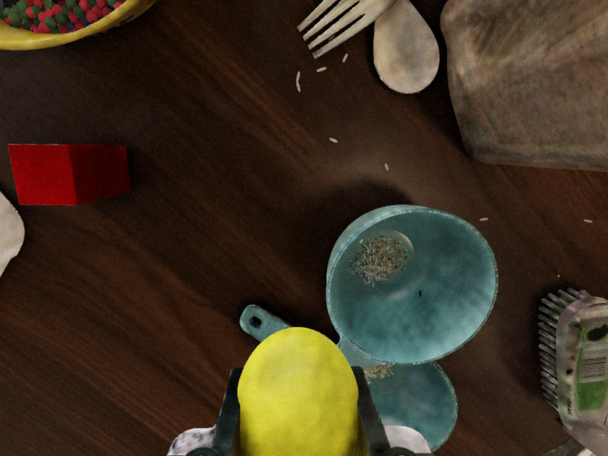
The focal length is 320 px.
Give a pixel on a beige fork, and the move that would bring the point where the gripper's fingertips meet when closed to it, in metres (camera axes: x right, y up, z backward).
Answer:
[366,8], offset (0.037, 0.185, -0.048)

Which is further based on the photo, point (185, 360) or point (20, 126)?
point (185, 360)

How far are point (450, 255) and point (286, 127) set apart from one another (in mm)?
133

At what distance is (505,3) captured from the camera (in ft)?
0.484

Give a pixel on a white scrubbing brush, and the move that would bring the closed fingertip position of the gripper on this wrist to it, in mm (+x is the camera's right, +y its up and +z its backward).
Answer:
[584,403], offset (197, -58, -102)

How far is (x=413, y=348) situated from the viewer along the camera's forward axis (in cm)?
19.7

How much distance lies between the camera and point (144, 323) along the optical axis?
235 mm

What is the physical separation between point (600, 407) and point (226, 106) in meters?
0.328

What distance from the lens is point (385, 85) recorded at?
20.3 cm

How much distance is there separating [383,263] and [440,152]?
0.271 ft

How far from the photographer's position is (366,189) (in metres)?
0.219

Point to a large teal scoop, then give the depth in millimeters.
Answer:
[418,308], 221 millimeters

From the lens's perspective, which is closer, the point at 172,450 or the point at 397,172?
the point at 172,450

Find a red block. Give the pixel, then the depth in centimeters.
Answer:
[84,179], 16.1 centimeters

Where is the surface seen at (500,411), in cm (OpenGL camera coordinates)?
(15.8, -14.8, -26.8)

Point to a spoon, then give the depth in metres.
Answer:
(403, 42), 0.196 metres

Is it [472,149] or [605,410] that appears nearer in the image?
[472,149]

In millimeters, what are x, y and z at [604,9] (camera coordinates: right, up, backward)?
(92, 67, -103)

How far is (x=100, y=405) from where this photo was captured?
0.251m

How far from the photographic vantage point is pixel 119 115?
0.199m

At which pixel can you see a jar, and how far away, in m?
[509, 115], 0.159 m

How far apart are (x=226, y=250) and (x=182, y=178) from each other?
0.187 feet

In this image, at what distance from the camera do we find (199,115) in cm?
20.2
